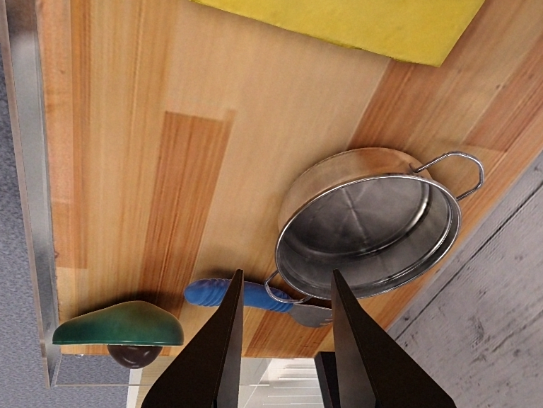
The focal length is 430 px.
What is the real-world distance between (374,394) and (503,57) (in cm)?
15.8

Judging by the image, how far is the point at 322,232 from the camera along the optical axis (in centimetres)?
25.8

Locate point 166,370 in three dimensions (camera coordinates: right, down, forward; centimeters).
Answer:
(-3.2, 5.1, 13.1)

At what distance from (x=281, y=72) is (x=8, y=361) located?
1.640 m

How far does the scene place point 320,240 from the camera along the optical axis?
10.35 inches

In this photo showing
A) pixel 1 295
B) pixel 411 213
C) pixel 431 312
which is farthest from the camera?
pixel 1 295

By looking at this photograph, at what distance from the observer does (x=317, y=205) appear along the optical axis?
24.1cm

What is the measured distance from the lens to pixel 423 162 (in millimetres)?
232

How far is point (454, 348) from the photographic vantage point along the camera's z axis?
0.945 ft

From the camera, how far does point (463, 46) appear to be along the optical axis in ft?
0.613

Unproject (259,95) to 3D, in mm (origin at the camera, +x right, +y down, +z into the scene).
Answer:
(-5, -48, 191)

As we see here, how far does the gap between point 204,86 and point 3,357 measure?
159.7cm

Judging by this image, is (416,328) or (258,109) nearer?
(258,109)

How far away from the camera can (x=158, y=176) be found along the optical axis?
21.5 cm

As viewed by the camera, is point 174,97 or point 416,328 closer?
point 174,97

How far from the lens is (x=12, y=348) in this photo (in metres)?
1.382

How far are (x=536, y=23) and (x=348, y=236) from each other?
0.468ft

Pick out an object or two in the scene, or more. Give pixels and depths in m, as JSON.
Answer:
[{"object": "silver metal pot", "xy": [378, 223], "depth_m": 0.259}, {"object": "green avocado", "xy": [129, 336], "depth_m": 0.242}]
